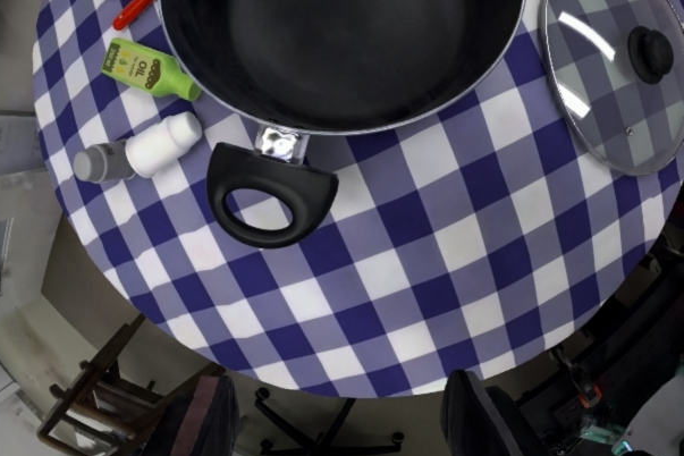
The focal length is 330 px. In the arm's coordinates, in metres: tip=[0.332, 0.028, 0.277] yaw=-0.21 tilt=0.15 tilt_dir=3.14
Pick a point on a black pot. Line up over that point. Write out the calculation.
Black pot: at (449, 0)
Spot straight below the gripper: (363, 210)
Error right in the picture ≈ 0.077 m
Error up in the picture ≈ 0.194 m
Picture right, in the arm's axes = (cos(yaw), sin(yaw)) = (cos(-0.21), sin(-0.21)) = (0.978, -0.208)
Picture up, in the arm's axes = (-sin(yaw), cos(yaw)) = (0.208, 0.978)
Move = error right · picture right + error up · picture up = 0.077 · (0.978, -0.208) + 0.194 · (0.208, 0.978) = (0.116, 0.174) m
Target = tip + move = (0.332, 0.028) + (0.116, 0.174) = (0.448, 0.202) m
Length of the move = √(0.116² + 0.174²) = 0.209 m
Lined up to begin with (within 0.02 m)? 0.209 ≥ 0.02, so no
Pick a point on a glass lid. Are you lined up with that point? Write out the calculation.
Glass lid: at (631, 115)
Spot straight below the gripper: (363, 210)
Error right in the picture ≈ 0.266 m
Error up in the picture ≈ 0.105 m
Picture right, in the arm's axes = (cos(yaw), sin(yaw)) = (cos(-0.21), sin(-0.21)) = (0.978, -0.208)
Picture up, in the arm's axes = (-sin(yaw), cos(yaw)) = (0.208, 0.978)
Move = error right · picture right + error up · picture up = 0.266 · (0.978, -0.208) + 0.105 · (0.208, 0.978) = (0.282, 0.047) m
Target = tip + move = (0.332, 0.028) + (0.282, 0.047) = (0.614, 0.075) m
Length of the move = √(0.282² + 0.047²) = 0.286 m
Lined up (within 0.02 m)? 0.286 ≥ 0.02, so no
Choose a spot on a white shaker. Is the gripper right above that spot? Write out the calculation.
White shaker: at (176, 132)
Spot straight below the gripper: (363, 210)
Error right in the picture ≈ -0.164 m
Error up in the picture ≈ 0.072 m
Picture right, in the arm's axes = (cos(yaw), sin(yaw)) = (cos(-0.21), sin(-0.21)) = (0.978, -0.208)
Picture up, in the arm's axes = (-sin(yaw), cos(yaw)) = (0.208, 0.978)
Move = error right · picture right + error up · picture up = -0.164 · (0.978, -0.208) + 0.072 · (0.208, 0.978) = (-0.145, 0.105) m
Target = tip + move = (0.332, 0.028) + (-0.145, 0.105) = (0.187, 0.133) m
Length of the move = √((-0.145)² + 0.105²) = 0.179 m
Lined up (within 0.02 m)? 0.179 ≥ 0.02, so no
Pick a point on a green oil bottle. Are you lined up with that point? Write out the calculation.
Green oil bottle: at (160, 82)
Spot straight below the gripper: (363, 210)
Error right in the picture ≈ -0.187 m
Error up in the picture ≈ 0.121 m
Picture right, in the arm's axes = (cos(yaw), sin(yaw)) = (cos(-0.21), sin(-0.21)) = (0.978, -0.208)
Picture up, in the arm's axes = (-sin(yaw), cos(yaw)) = (0.208, 0.978)
Move = error right · picture right + error up · picture up = -0.187 · (0.978, -0.208) + 0.121 · (0.208, 0.978) = (-0.158, 0.157) m
Target = tip + move = (0.332, 0.028) + (-0.158, 0.157) = (0.174, 0.185) m
Length of the move = √((-0.158)² + 0.157²) = 0.223 m
Lined up (within 0.02 m)? 0.223 ≥ 0.02, so no
